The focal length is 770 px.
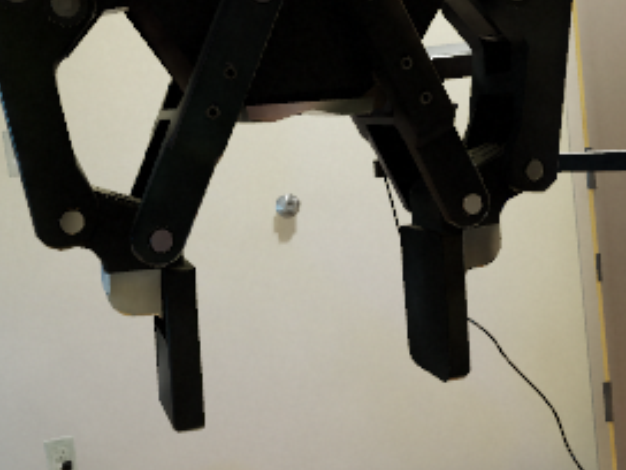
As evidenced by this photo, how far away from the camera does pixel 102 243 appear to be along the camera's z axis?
6.39 inches

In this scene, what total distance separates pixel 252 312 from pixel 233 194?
288 millimetres

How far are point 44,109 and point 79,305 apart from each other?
168.6cm

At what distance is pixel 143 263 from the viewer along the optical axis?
0.17 meters

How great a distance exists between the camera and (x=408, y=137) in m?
0.18

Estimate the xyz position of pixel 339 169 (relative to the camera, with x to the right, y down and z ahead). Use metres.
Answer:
(0.060, -0.164, 1.869)

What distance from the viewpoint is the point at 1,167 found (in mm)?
1667

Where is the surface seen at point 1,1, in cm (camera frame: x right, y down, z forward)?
(-6.1, -4.6, 14.3)

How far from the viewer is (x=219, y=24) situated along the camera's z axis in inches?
6.12

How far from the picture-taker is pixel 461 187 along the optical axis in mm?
184

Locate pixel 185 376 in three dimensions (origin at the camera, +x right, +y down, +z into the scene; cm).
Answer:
(-2.9, 3.1, 17.0)

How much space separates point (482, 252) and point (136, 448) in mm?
1771

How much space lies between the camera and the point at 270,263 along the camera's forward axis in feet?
6.09

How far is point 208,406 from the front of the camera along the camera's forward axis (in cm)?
186.3

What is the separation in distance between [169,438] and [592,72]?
1401mm

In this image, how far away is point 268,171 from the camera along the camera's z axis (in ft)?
5.99
